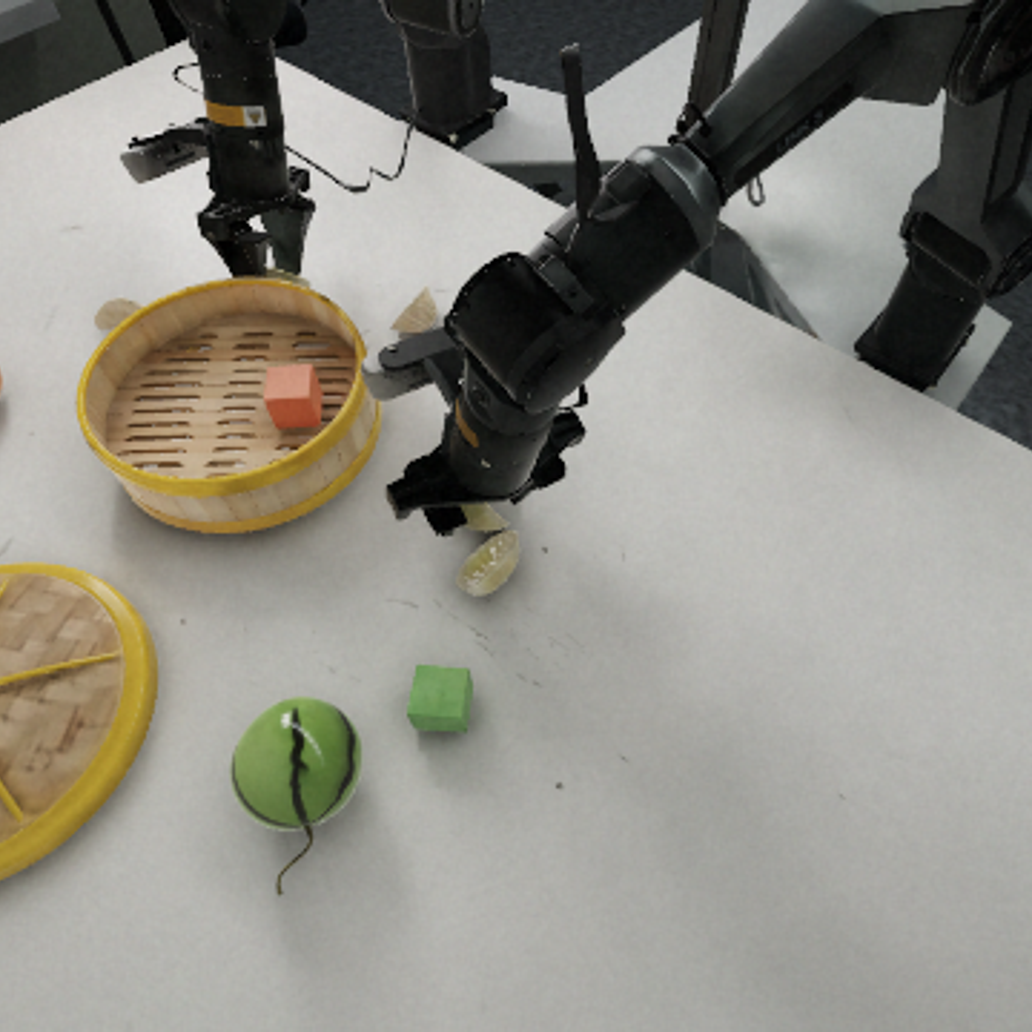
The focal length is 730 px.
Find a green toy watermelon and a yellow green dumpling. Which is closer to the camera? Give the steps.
Green toy watermelon: pixel (316, 769), depth ≈ 41.0 cm
Yellow green dumpling: pixel (485, 577), depth ≈ 52.6 cm
Depths: 41.0 < 52.6
Closer to the camera: green toy watermelon
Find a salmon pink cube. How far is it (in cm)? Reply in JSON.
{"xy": [299, 385], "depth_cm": 56.6}
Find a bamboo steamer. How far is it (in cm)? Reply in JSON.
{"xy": [219, 382], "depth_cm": 61.1}
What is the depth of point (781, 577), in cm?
55.5
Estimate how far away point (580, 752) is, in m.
0.484
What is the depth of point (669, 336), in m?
0.687
